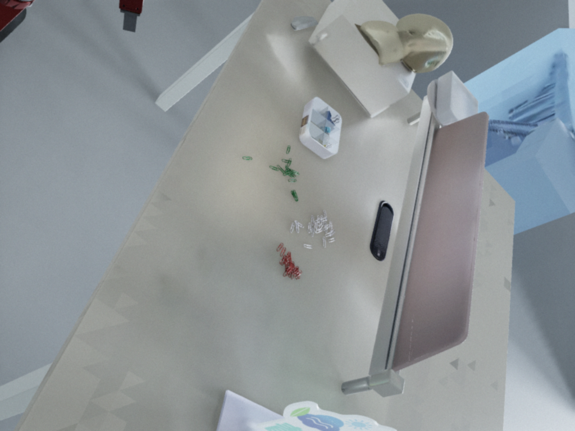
Q1. i need the depth for the pinkish divider at pixel 460,169
Answer in m.
A1. 1.69 m

Q2. I want to know how far the pinkish divider at pixel 460,169 is from the large white box at pixel 364,76. Answer in m.
A2. 0.41 m

Q3. Does the spot at 439,210 fall at a range of less than 2 m from the camera?
A3. yes

Q4. Quick one: depth of the spot at 383,214 in m?
A4. 1.82 m

